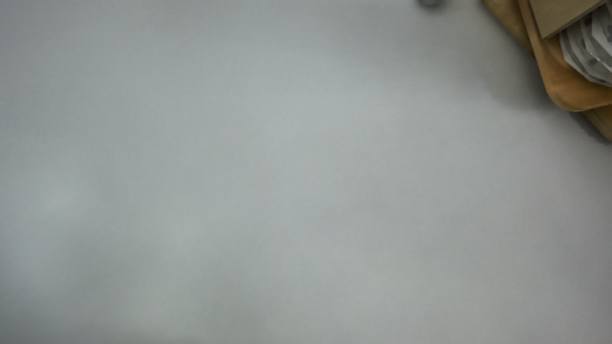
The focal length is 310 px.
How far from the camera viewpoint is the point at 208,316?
21.9 cm

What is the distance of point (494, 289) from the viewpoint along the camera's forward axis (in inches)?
9.12

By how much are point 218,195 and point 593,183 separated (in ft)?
0.948

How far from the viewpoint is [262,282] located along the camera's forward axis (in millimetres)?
223

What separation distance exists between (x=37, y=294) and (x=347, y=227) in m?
0.219

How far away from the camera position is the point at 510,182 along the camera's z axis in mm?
241

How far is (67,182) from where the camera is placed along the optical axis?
0.223 m

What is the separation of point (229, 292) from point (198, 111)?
0.440 ft

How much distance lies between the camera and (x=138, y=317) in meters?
0.216

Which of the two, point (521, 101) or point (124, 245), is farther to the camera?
point (521, 101)

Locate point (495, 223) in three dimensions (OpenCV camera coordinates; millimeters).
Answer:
(144, 39, 237)

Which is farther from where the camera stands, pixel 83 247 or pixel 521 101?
pixel 521 101

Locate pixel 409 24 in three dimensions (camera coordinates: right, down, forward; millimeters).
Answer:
(83, -118, 251)

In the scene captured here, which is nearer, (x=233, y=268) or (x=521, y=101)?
(x=233, y=268)

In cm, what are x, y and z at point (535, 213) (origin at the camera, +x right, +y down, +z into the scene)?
(17.5, 3.2, 24.0)

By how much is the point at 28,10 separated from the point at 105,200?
157 millimetres

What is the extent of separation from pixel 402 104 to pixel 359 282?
0.138m

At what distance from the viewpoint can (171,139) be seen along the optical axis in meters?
0.231

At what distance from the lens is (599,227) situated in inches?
9.49

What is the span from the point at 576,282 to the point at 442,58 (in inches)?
7.79

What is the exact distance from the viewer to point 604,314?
234 millimetres
